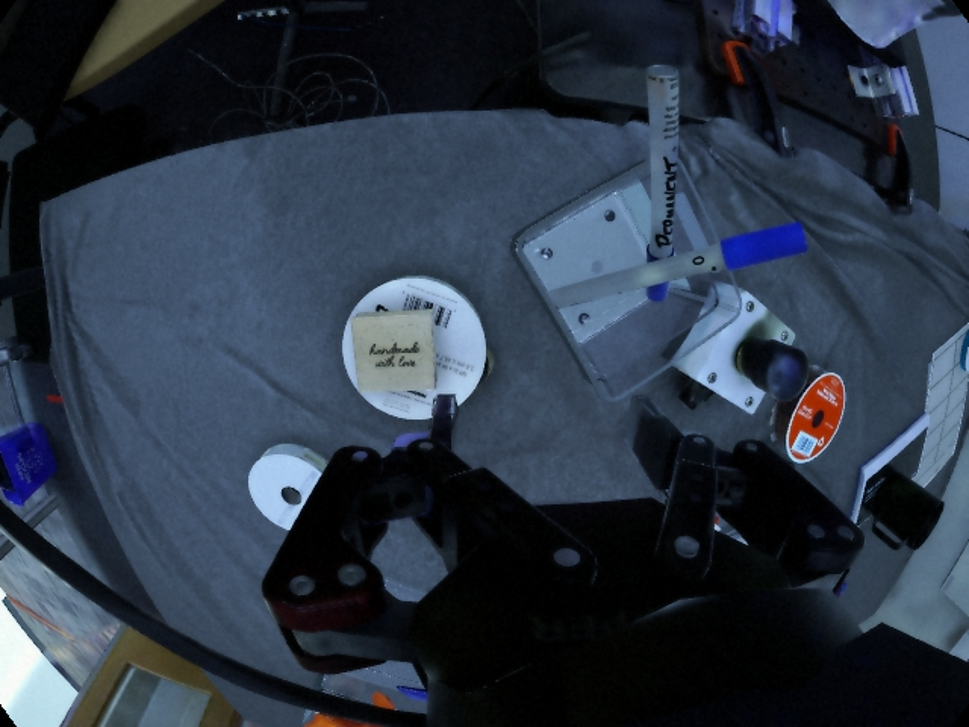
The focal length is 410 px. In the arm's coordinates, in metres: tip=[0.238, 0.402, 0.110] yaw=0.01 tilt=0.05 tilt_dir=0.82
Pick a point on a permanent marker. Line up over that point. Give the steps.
Permanent marker: at (662, 199)
Spot straight below the gripper: (506, 337)
Error right in the picture ≈ 0.064 m
Error up in the picture ≈ 0.097 m
Picture right, in the arm's axes = (cos(yaw), sin(yaw)) = (cos(0.01), sin(0.01)) = (1.000, 0.010)
Picture up, in the arm's axes = (-sin(yaw), cos(yaw)) = (-0.010, 1.000)
Move = error right × picture right + error up × picture up = 0.064 × (1.000, 0.010) + 0.097 × (-0.010, 1.000) = (0.063, 0.098) m
Goal = tip + move = (0.238, 0.402) + (0.063, 0.098) = (0.301, 0.500) m
Distance to move = √(0.063² + 0.098²) = 0.117 m
Lined up to begin with (within 0.02 m)? 0.117 ≥ 0.02, so no
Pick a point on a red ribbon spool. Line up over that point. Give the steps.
Red ribbon spool: at (807, 412)
Spot straight below the gripper: (506, 337)
Error right in the picture ≈ 0.301 m
Error up in the picture ≈ -0.058 m
Picture right, in the arm's axes = (cos(yaw), sin(yaw)) = (cos(0.01), sin(0.01)) = (1.000, 0.010)
Picture up, in the arm's axes = (-sin(yaw), cos(yaw)) = (-0.010, 1.000)
Move = error right × picture right + error up × picture up = 0.301 × (1.000, 0.010) + (-0.058) × (-0.010, 1.000) = (0.302, -0.055) m
Goal = tip + move = (0.238, 0.402) + (0.302, -0.055) = (0.540, 0.347) m
Distance to move = √(0.302² + (-0.055)²) = 0.307 m
Lined up to begin with (within 0.02 m)? 0.307 ≥ 0.02, so no
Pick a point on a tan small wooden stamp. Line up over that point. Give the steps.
Tan small wooden stamp: at (398, 343)
Spot straight below the gripper: (506, 337)
Error right in the picture ≈ -0.071 m
Error up in the picture ≈ 0.007 m
Picture right, in the arm's axes = (cos(yaw), sin(yaw)) = (cos(0.01), sin(0.01)) = (1.000, 0.010)
Picture up, in the arm's axes = (-sin(yaw), cos(yaw)) = (-0.010, 1.000)
Move = error right × picture right + error up × picture up = -0.071 × (1.000, 0.010) + 0.007 × (-0.010, 1.000) = (-0.071, 0.006) m
Goal = tip + move = (0.238, 0.402) + (-0.071, 0.006) = (0.167, 0.408) m
Distance to move = √((-0.071)² + 0.006²) = 0.071 m
Lined up to begin with (within 0.02 m)? 0.071 ≥ 0.02, so no
